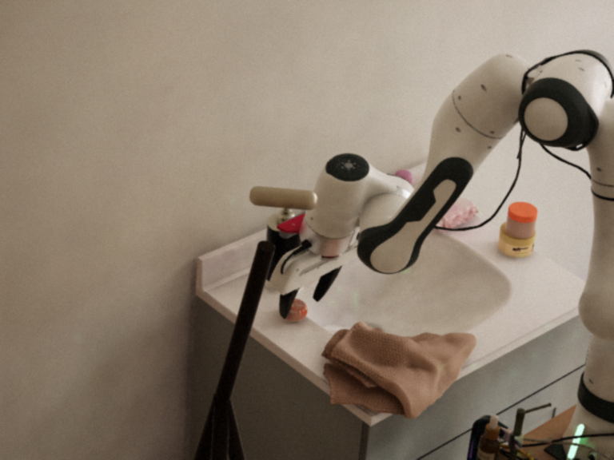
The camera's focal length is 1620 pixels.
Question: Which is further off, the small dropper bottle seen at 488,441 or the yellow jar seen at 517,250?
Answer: the yellow jar

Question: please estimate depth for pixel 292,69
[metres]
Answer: about 2.89 metres

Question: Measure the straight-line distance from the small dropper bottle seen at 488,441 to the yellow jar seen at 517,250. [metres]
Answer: about 0.59 metres

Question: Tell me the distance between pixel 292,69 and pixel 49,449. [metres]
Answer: about 0.80 metres

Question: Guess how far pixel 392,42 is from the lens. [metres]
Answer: about 3.05 metres

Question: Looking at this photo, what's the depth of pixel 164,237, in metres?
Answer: about 2.85 metres

